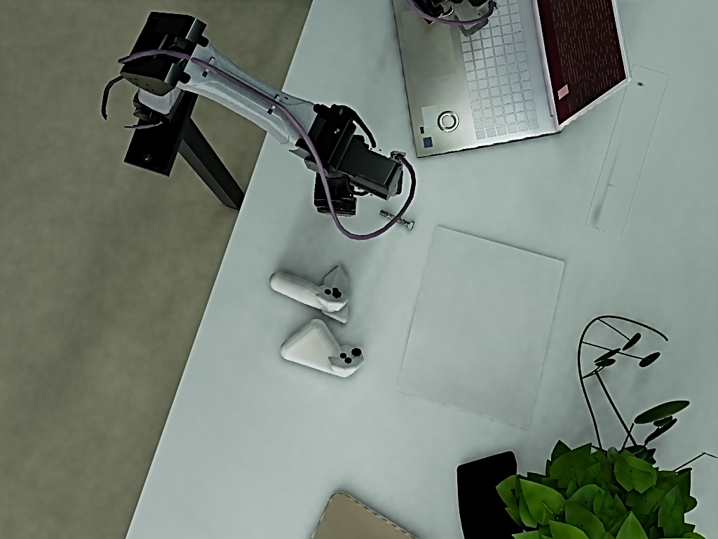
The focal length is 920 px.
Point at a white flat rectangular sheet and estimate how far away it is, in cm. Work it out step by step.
Position in the image: (492, 314)
Edges: (462, 409), (501, 244)
Apparent size = √((501 - 462)² + (409 - 244)²) = 170 px
True size ≈ 28.6 cm
Depth = focal length × true size / apparent size = 920 × 28.6 / 170 = 154.8 cm
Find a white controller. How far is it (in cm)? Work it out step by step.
Position in the image: (338, 358)
Edges: (295, 333), (349, 375)
Apparent size = √((349 - 295)² + (375 - 333)²) = 68 px
True size ≈ 11.4 cm
Depth = focal length × true size / apparent size = 920 × 11.4 / 68 = 154.2 cm
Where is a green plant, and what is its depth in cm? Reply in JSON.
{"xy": [622, 481], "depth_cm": 124.4}
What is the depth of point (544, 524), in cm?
123.8
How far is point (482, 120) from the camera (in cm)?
157.6
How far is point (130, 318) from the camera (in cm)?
232.0
